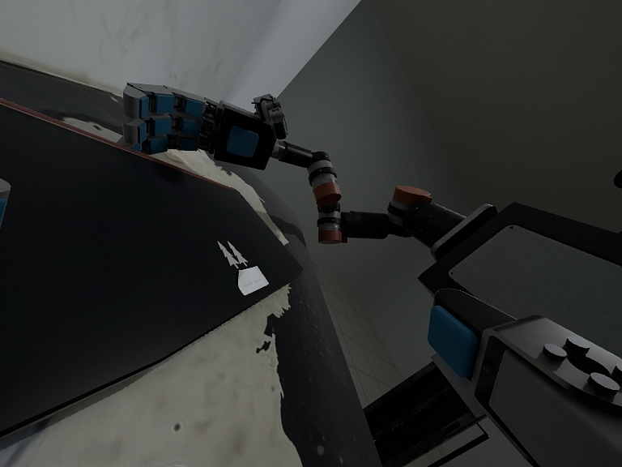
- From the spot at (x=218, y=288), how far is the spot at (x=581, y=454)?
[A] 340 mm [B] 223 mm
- B
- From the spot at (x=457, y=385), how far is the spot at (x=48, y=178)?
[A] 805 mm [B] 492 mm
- A
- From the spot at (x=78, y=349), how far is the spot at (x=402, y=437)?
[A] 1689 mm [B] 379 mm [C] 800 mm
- C
